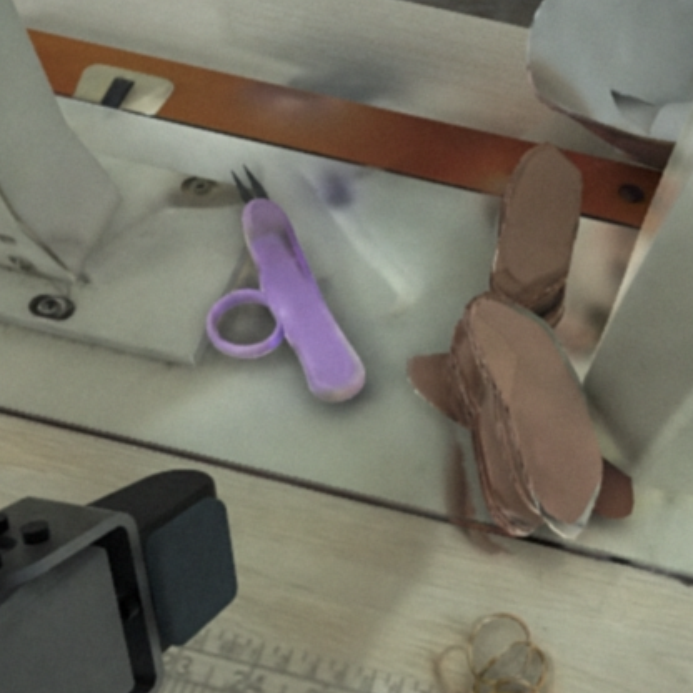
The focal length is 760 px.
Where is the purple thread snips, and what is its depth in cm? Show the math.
Position in the image: (277, 237)
Edge pixels: (206, 327), (311, 274)
Apparent span = sqrt((311 - 206)^2 + (327 - 274)^2) = 118 px
Actual span ≈ 5.0 cm
Depth = focal length * actual span / apparent span = 760 * 5.0 / 118 = 32.2 cm
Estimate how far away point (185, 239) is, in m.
0.348
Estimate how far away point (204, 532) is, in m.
0.133
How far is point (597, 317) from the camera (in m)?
0.359
